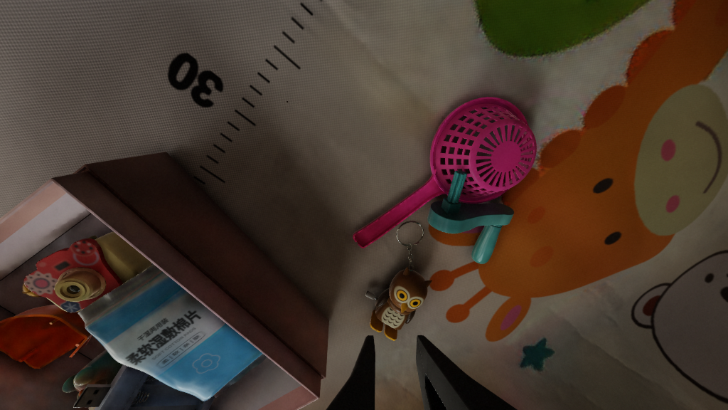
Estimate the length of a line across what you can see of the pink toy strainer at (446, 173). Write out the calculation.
Real size ≈ 15.2 cm
Edge pixels: (353, 237), (526, 119)
Size in the image = √((526 - 353)² + (237 - 119)²) = 209 px
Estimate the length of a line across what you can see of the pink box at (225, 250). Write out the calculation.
Real size ≈ 19.8 cm
Edge pixels: (116, 159), (328, 336)
Size in the image = √((328 - 116)² + (336 - 159)²) = 276 px
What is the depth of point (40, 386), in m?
0.179
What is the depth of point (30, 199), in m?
0.101
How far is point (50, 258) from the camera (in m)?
0.149
